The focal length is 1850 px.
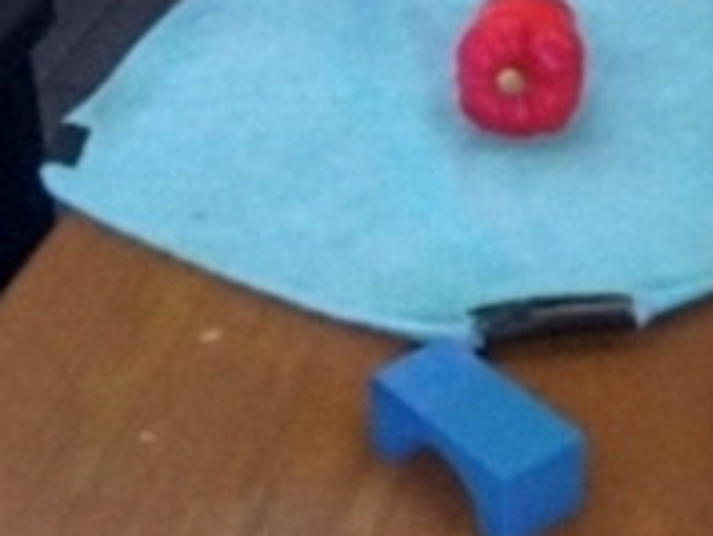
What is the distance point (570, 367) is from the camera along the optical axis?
0.596 m

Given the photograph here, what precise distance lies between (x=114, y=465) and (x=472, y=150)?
0.205 m

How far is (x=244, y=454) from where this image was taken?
56.7cm

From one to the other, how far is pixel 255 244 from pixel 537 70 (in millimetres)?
123

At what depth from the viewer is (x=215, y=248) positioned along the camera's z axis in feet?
2.135

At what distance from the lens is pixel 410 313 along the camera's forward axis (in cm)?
61.5

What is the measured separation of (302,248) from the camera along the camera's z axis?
0.650 meters

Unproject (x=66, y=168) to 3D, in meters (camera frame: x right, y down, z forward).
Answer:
(-0.109, -0.038, 0.692)

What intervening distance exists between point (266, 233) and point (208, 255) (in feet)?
0.079

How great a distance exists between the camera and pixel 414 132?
2.313 feet

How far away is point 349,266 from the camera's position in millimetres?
640

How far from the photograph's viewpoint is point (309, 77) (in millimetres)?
746

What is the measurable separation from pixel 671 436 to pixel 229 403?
136 millimetres

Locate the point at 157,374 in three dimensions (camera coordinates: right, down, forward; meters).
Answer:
(-0.065, 0.035, 0.599)
